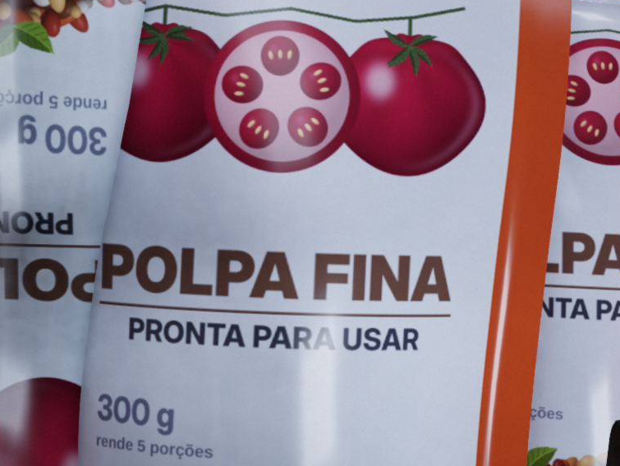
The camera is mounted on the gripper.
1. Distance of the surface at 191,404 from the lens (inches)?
9.2 inches.
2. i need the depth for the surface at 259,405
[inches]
9.1 inches.
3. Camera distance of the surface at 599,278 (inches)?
10.6 inches.
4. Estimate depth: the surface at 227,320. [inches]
9.2 inches.
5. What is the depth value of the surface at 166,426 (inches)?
9.2 inches.
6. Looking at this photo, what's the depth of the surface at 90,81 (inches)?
9.3 inches.
